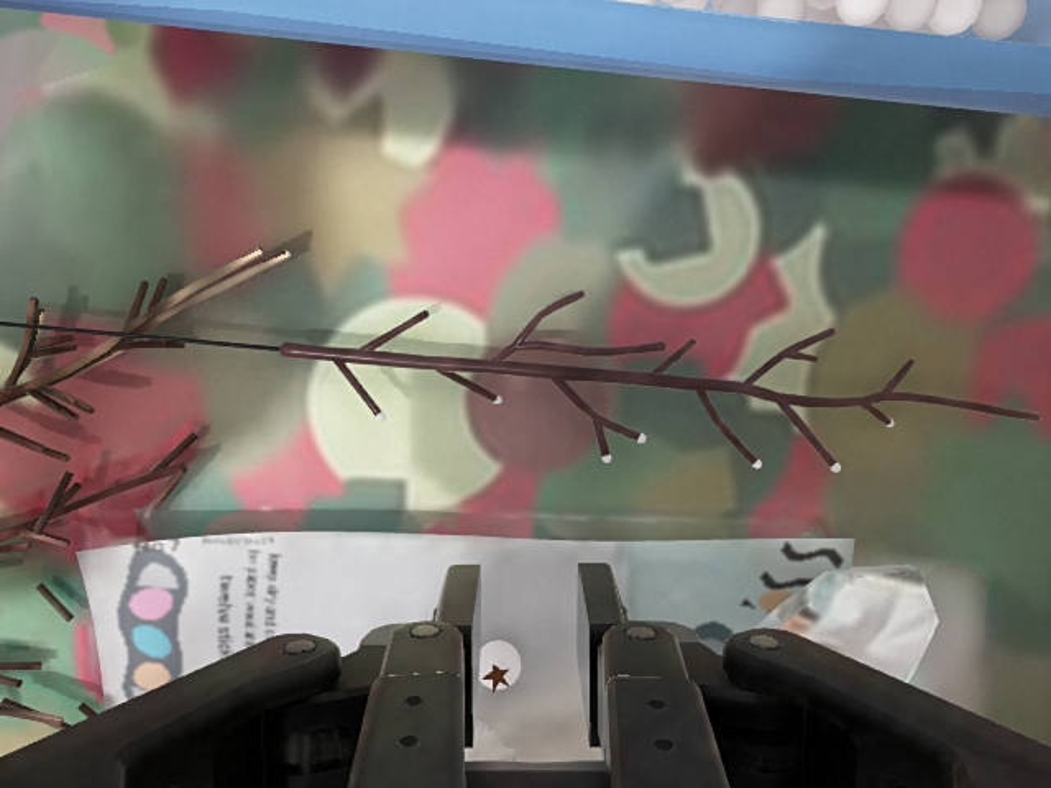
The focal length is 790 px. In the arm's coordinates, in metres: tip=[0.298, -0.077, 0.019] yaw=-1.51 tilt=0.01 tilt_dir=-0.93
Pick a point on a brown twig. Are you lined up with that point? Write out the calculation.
Brown twig: pixel (288, 350)
Going straight down, the gripper lands at: (527, 555)
Error right in the image ≈ -0.061 m
Error up in the image ≈ 0.055 m
Image right, in the arm's axes = (cos(yaw), sin(yaw)) = (cos(-1.51), sin(-1.51)) = (0.061, -0.998)
Image up, in the arm's axes = (-sin(yaw), cos(yaw)) = (0.998, 0.061)
Move = error right × image right + error up × image up = -0.061 × (0.061, -0.998) + 0.055 × (0.998, 0.061) = (0.051, 0.064) m
Goal = tip + move = (0.298, -0.077) + (0.051, 0.064) = (0.349, -0.013) m
Distance to move = √(0.051² + 0.064²) = 0.082 m
Lined up (within 0.02 m)? 0.082 ≥ 0.02, so no
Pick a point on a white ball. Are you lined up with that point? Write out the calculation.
White ball: pixel (496, 657)
Going straight down, the gripper lands at: (527, 555)
Error right in the image ≈ -0.008 m
Error up in the image ≈ -0.026 m
Image right, in the arm's axes = (cos(yaw), sin(yaw)) = (cos(-1.51), sin(-1.51)) = (0.061, -0.998)
Image up, in the arm's axes = (-sin(yaw), cos(yaw)) = (0.998, 0.061)
Move = error right × image right + error up × image up = -0.008 × (0.061, -0.998) + (-0.026) × (0.998, 0.061) = (-0.026, 0.006) m
Goal = tip + move = (0.298, -0.077) + (-0.026, 0.006) = (0.272, -0.071) m
Distance to move = √((-0.026)² + 0.006²) = 0.027 m
Lined up (within 0.02 m)? 0.027 ≥ 0.02, so no
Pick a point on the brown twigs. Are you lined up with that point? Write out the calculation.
Brown twigs: pixel (30, 529)
Going straight down, the gripper lands at: (527, 555)
Error right in the image ≈ -0.130 m
Error up in the image ≈ 0.007 m
Image right, in the arm's axes = (cos(yaw), sin(yaw)) = (cos(-1.51), sin(-1.51)) = (0.061, -0.998)
Image up, in the arm's axes = (-sin(yaw), cos(yaw)) = (0.998, 0.061)
Move = error right × image right + error up × image up = -0.130 × (0.061, -0.998) + 0.007 × (0.998, 0.061) = (-0.001, 0.130) m
Goal = tip + move = (0.298, -0.077) + (-0.001, 0.130) = (0.297, 0.053) m
Distance to move = √((-0.001)² + 0.130²) = 0.130 m
Lined up (within 0.02 m)? 0.130 ≥ 0.02, so no
